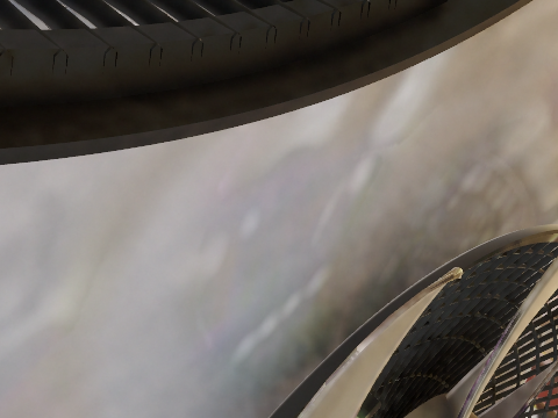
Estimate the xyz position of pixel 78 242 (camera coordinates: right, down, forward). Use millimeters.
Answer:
(-58, 10, 204)

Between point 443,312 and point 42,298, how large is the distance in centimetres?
21.4

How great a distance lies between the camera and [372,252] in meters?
0.320

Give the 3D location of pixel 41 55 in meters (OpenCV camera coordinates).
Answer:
(-0.028, -0.018, 0.083)

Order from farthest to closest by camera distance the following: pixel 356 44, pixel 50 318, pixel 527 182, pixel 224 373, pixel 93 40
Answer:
1. pixel 527 182
2. pixel 224 373
3. pixel 50 318
4. pixel 356 44
5. pixel 93 40

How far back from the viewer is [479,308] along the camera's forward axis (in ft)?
1.233

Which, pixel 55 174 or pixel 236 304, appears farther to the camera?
pixel 236 304

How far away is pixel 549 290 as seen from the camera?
27.2 cm

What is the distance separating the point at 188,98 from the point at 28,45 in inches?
0.92

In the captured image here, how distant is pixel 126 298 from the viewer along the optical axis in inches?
9.00

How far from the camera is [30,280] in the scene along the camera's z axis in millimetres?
199

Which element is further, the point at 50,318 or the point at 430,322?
the point at 430,322

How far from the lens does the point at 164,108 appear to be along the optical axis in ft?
0.310

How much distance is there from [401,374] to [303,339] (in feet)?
0.308

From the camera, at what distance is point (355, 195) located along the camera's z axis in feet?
0.948

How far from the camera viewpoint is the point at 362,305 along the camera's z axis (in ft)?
1.108

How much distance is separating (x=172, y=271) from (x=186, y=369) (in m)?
0.051

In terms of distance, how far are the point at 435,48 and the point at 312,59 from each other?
0.023 meters

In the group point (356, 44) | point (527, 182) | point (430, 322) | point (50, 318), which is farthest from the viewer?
point (527, 182)

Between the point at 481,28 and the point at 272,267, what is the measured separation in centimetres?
16.0

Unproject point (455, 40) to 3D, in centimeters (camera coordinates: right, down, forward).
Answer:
(3.1, -3.0, 12.5)

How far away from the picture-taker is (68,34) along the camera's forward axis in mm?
89

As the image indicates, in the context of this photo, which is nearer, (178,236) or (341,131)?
(178,236)
